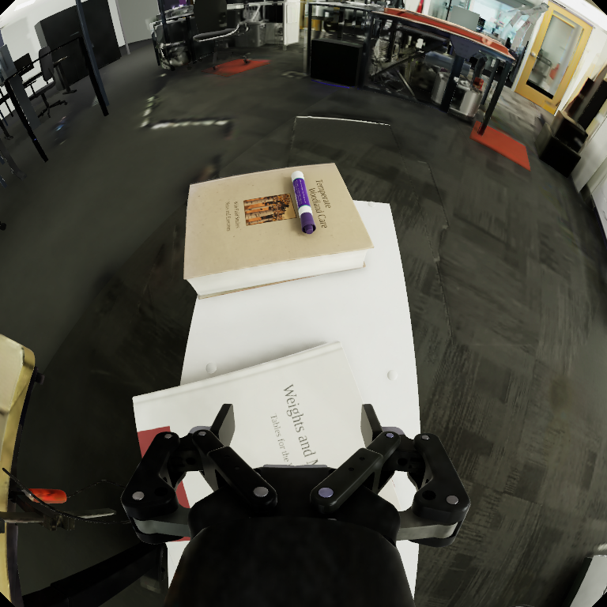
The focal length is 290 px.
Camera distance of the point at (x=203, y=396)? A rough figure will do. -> 28 centimetres, roughly.
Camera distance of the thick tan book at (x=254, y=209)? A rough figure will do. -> 38 centimetres, roughly.
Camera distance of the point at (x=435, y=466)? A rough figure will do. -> 11 centimetres, roughly.
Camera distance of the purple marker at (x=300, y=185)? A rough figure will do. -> 38 centimetres, roughly.
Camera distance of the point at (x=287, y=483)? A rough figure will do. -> 11 centimetres, roughly.
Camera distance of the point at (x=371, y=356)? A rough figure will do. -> 35 centimetres, roughly.
